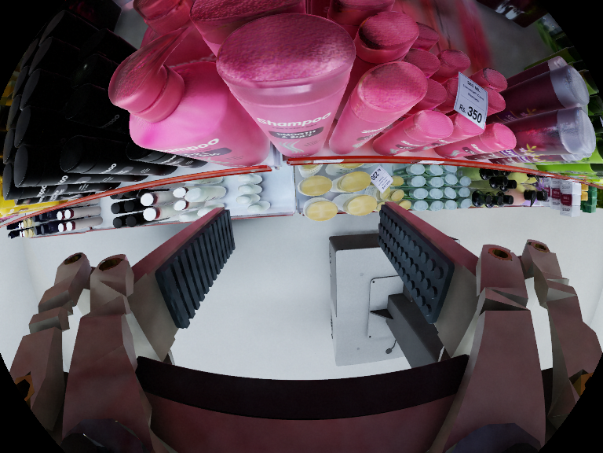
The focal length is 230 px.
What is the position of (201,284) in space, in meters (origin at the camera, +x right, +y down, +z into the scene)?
(-0.033, 0.019, 0.067)

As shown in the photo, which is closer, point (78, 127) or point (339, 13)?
point (339, 13)

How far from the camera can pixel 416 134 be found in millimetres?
168

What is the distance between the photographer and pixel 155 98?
8.7 centimetres

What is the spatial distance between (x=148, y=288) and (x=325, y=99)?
0.105m

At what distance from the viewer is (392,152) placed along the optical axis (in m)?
0.257

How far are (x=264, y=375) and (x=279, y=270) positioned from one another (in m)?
0.730

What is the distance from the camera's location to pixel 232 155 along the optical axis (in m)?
0.197

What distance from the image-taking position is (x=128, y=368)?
0.017 m

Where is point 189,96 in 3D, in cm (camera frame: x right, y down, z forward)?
(-6.7, -7.7, 10.7)

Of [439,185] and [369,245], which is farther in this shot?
[369,245]

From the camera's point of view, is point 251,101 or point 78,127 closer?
point 251,101

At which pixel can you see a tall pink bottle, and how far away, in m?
(302,79), 0.074 m

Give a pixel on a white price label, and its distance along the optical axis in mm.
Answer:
[467, 90], 144 mm

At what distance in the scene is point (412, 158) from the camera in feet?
0.851

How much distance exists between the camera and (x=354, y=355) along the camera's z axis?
0.790m

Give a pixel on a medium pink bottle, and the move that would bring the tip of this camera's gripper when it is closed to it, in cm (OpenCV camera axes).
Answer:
(390, 90), offset (5.1, -7.8, 0.3)

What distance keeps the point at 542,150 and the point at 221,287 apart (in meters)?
1.233

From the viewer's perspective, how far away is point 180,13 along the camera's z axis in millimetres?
86

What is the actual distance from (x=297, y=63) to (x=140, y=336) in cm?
10.2
